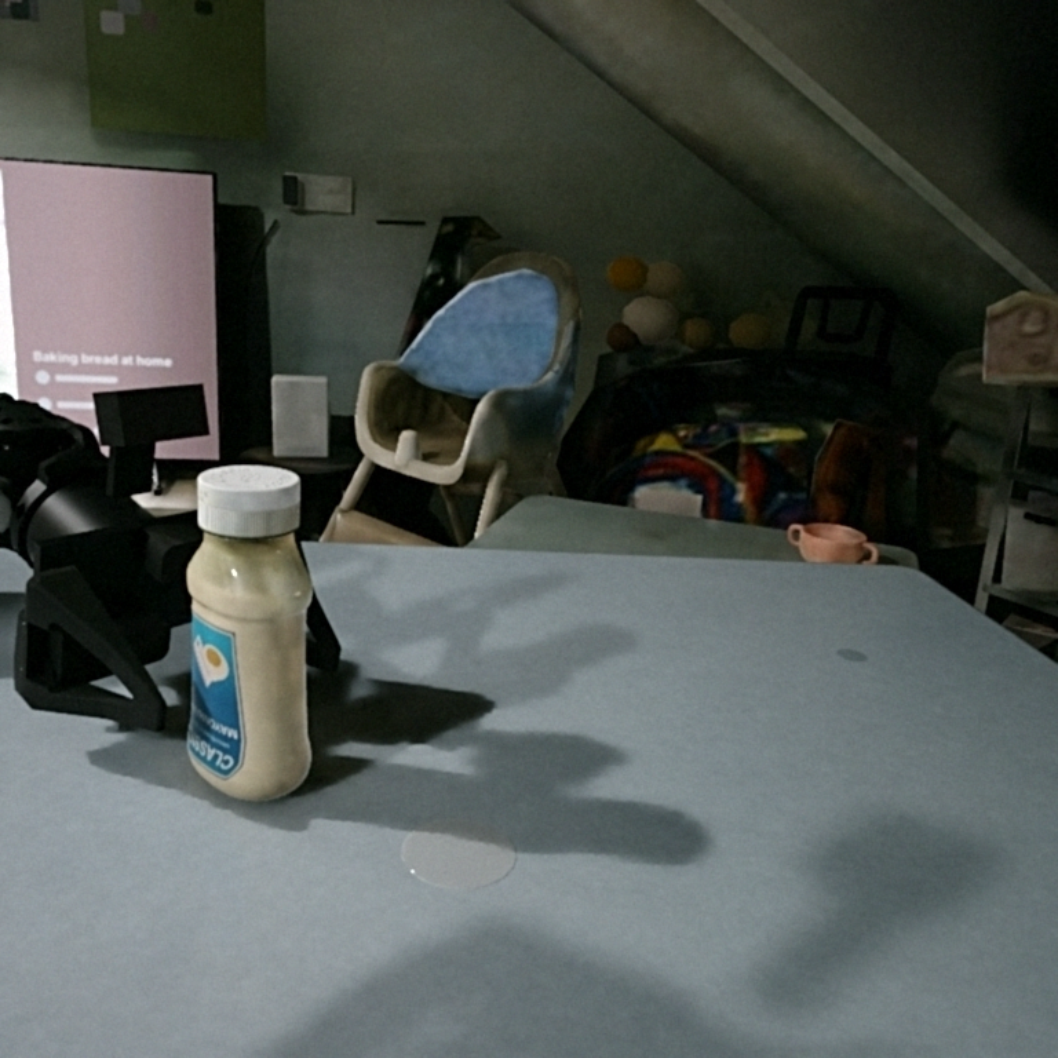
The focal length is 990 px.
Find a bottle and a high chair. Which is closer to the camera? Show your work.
Bottle: at (241, 664), depth ~ 40.2 cm
High chair: at (473, 356), depth ~ 199.1 cm
Compare the depths: 40.2 < 199.1
Closer to the camera: bottle
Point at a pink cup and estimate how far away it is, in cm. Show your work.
Position in the image: (830, 550)
Edge pixels: (789, 541), (873, 545)
Apparent span = sqrt((873 - 789)**2 + (545 - 541)**2) = 84 px
Real span ~ 14.5 cm
Depth = focal length * real span / apparent span = 990 * 14.5 / 84 = 170.9 cm
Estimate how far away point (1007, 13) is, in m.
1.64
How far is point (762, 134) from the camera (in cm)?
206.1
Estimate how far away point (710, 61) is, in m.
1.86
